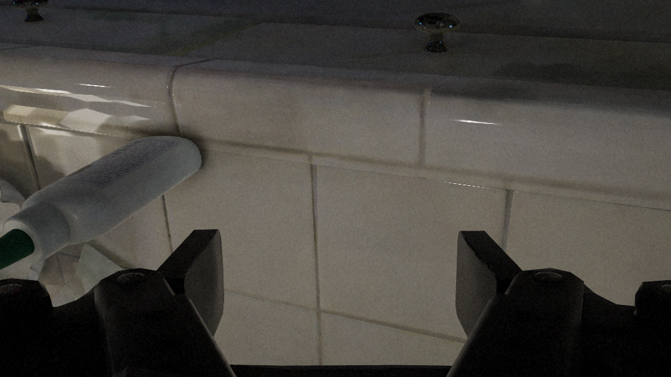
Euclidean distance the spot at (380, 222) to the white glue bottle at (29, 233) - 184 mm
less depth (the spot at (380, 222) vs the white glue bottle at (29, 233)) - the white glue bottle at (29, 233)
straight-line distance the spot at (524, 311) to the spot at (535, 200) - 250 mm
depth reading for the spot at (93, 213) - 304 mm
